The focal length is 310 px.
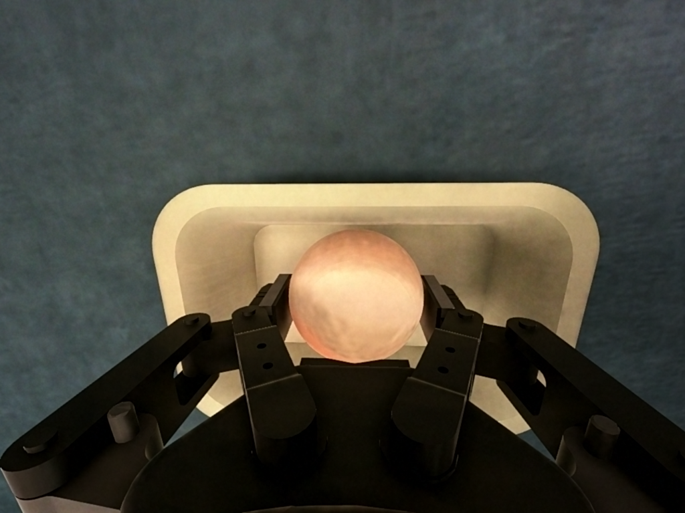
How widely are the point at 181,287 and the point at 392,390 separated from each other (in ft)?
0.359

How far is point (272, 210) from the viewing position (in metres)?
0.128

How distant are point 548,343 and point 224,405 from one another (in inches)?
5.95

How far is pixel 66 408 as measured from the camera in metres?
0.069

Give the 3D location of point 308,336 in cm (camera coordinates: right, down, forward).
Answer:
(-1.4, 3.4, 12.9)

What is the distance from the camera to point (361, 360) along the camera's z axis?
12.9cm

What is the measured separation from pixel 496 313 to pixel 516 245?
0.042m

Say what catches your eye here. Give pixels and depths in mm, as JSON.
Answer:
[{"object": "peach coloured sphere", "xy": [350, 307], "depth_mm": 117}]

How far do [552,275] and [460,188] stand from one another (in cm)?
5.9

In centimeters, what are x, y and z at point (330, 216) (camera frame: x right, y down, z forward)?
(-0.5, -1.7, 13.1)

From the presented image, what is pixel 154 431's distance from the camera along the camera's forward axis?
72mm

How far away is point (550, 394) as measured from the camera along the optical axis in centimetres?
8.3

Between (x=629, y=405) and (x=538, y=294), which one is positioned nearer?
(x=629, y=405)

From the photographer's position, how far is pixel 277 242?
0.175 meters

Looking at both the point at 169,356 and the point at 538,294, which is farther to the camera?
the point at 538,294

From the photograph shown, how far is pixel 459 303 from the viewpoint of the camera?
12.7cm

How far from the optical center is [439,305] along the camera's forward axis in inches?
4.60

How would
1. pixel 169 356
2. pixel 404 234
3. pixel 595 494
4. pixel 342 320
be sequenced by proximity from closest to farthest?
pixel 595 494 < pixel 169 356 < pixel 342 320 < pixel 404 234
